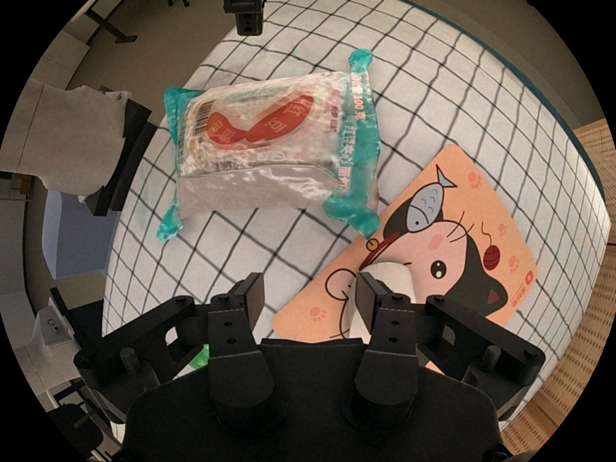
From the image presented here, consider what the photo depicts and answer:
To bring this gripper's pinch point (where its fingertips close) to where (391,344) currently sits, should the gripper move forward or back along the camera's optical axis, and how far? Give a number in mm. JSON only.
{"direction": "back", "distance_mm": 81}

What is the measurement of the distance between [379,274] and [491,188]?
0.497 feet

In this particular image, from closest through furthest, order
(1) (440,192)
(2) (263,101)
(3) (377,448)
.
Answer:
1. (3) (377,448)
2. (2) (263,101)
3. (1) (440,192)

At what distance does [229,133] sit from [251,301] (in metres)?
0.13

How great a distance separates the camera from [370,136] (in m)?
0.16

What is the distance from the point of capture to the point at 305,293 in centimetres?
19.1

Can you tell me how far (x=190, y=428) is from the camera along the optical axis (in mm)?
25

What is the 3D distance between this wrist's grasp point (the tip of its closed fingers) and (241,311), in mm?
67

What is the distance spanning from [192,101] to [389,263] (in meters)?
0.25

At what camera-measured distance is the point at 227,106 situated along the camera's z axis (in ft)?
0.51

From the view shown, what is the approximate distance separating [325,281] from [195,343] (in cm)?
12.9

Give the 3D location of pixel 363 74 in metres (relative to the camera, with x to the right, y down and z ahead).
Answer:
(0.051, -0.143, 0.161)

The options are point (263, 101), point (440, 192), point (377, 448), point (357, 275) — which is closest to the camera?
point (377, 448)

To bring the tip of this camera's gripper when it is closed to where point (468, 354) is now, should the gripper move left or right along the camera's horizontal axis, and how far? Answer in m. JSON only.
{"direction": "right", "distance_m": 0.053}

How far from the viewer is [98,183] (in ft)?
0.65

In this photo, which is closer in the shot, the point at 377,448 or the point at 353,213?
the point at 377,448

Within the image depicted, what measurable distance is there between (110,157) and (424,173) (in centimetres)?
36.4

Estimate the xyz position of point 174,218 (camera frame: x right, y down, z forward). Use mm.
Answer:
(-134, -12, 192)

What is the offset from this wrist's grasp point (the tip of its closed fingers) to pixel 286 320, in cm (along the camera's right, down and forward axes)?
(-2.1, 4.9, 6.7)

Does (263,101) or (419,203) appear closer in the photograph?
(263,101)

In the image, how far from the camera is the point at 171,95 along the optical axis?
185 mm

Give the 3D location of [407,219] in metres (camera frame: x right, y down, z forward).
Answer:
(0.087, -0.010, 0.179)

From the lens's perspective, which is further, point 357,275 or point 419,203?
point 419,203

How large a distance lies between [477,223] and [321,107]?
18.1cm

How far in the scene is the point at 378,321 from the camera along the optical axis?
0.192 feet

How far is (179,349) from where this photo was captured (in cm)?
7.1

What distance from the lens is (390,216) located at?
18.1 cm
